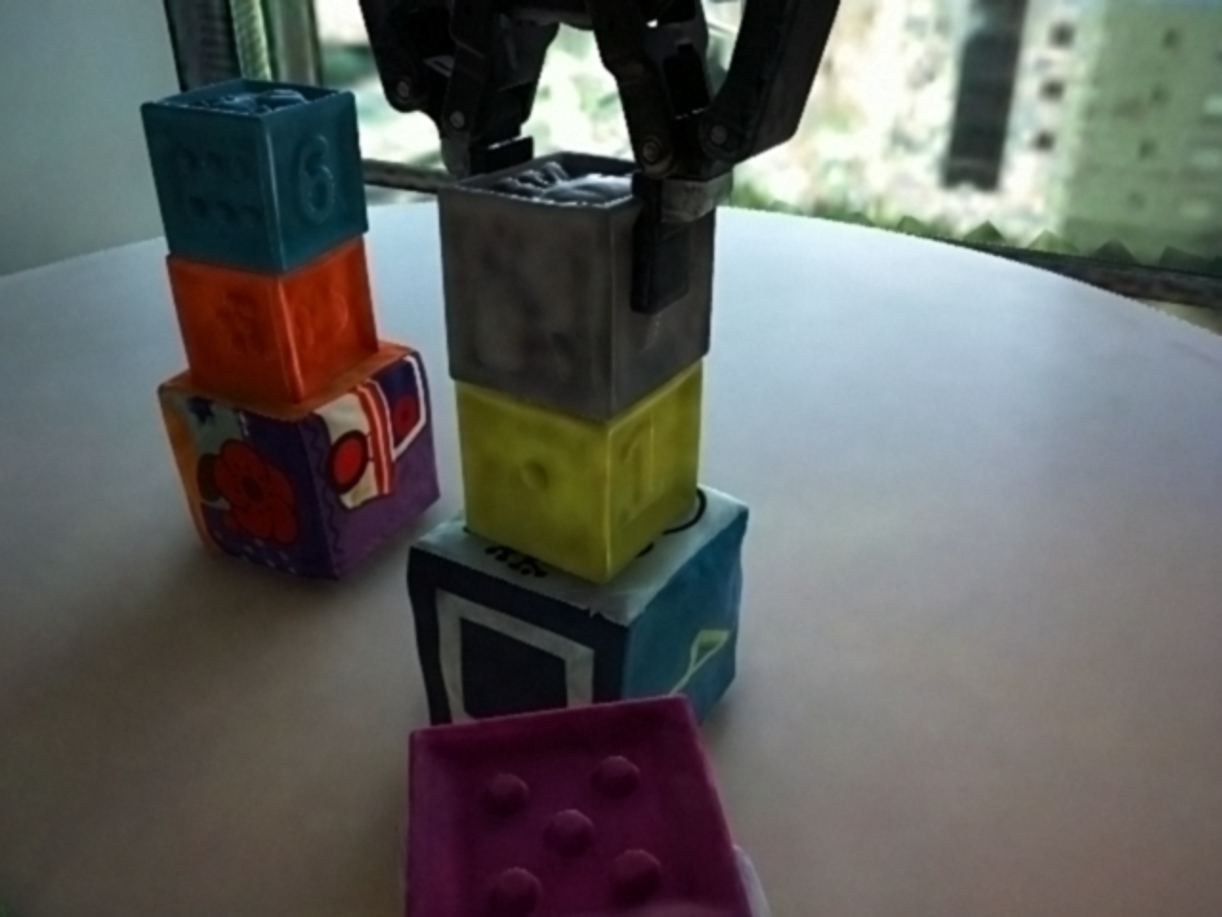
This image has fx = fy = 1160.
[INFO] object width the blue block at (228, 169): 7.5cm
